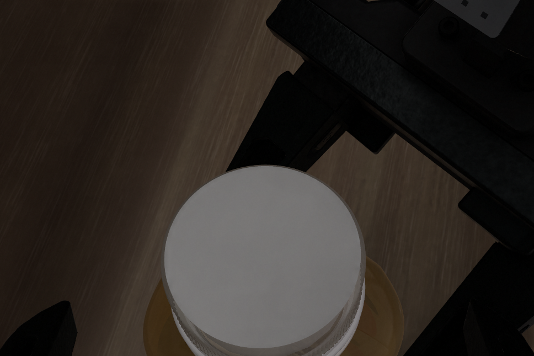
The left/right displacement of the surface at <209, 30> relative to the tool tip is 6 centimetres left.
From the end effector fingertips to the surface at <453, 27> it is 8 centimetres.
Relative to the gripper, the surface at <406, 269> is on the right.
